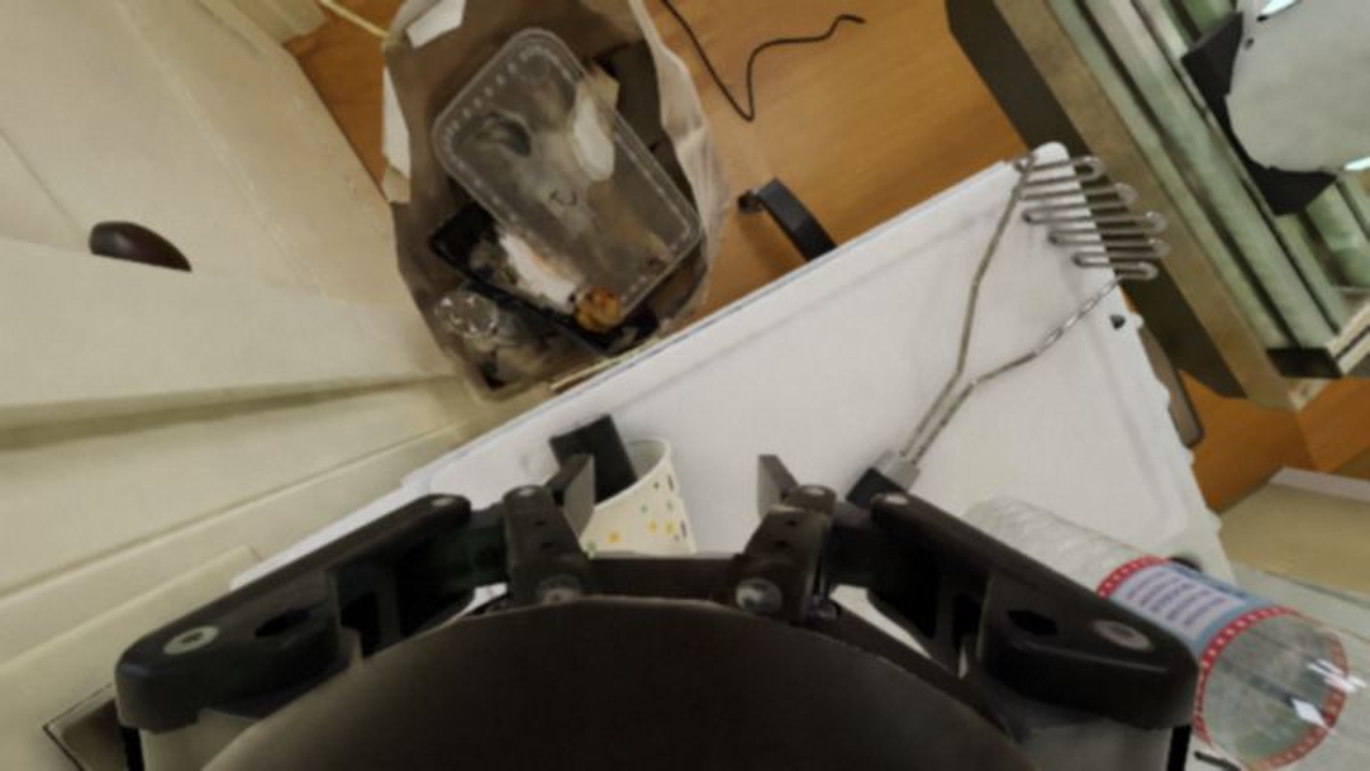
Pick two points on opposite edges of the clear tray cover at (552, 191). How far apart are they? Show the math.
Physical size: about 16.1 cm
Endpoints: (511, 233), (624, 121)
Size in pixels = sqrt((624 - 511)^2 + (233 - 121)^2) = 159 px
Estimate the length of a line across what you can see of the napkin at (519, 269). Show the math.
Physical size: about 10.1 cm
Endpoints: (488, 241), (559, 305)
Size in pixels = sqrt((559 - 488)^2 + (305 - 241)^2) = 96 px
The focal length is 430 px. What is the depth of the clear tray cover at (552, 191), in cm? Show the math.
Depth = focal length * physical size / size in pixels = 430 * 16.1 / 159 = 43.5 cm
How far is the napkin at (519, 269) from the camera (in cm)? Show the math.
Depth = focal length * physical size / size in pixels = 430 * 10.1 / 96 = 45.2 cm
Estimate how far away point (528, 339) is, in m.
0.44
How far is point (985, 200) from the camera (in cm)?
27.6
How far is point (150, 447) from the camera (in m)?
0.23
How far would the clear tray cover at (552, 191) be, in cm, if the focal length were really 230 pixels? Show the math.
Depth = focal length * physical size / size in pixels = 230 * 16.1 / 159 = 23.3 cm
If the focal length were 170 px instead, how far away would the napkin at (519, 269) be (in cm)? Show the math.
Depth = focal length * physical size / size in pixels = 170 * 10.1 / 96 = 17.9 cm
